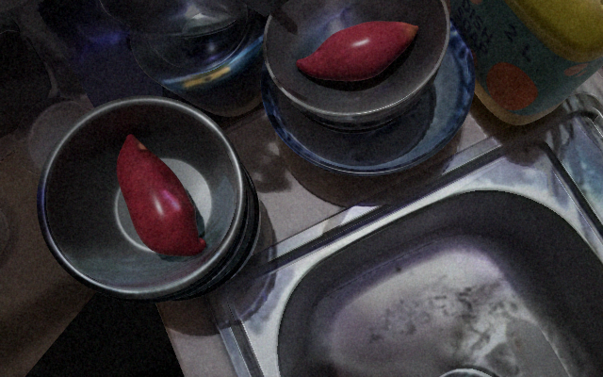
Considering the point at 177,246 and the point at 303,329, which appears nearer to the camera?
the point at 177,246

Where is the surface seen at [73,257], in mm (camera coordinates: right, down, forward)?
(-152, 46, 309)

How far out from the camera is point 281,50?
1.270ft

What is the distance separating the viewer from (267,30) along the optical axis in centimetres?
37.0

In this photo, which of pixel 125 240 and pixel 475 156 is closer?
pixel 125 240

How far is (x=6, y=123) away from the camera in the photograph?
52.45 inches

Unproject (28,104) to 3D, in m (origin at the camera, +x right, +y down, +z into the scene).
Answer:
(-0.795, -0.246, 1.355)

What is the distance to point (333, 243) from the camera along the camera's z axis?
455 mm

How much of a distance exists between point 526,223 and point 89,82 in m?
0.997

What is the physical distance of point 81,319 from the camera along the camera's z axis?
979 millimetres

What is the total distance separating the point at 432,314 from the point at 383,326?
62 millimetres

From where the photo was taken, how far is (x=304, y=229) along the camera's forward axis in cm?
44.8

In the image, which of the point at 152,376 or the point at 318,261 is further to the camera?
the point at 152,376

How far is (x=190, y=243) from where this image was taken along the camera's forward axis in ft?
1.099

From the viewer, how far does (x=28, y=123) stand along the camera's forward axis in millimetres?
1247

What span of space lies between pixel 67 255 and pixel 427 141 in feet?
0.970

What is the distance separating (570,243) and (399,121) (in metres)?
0.203
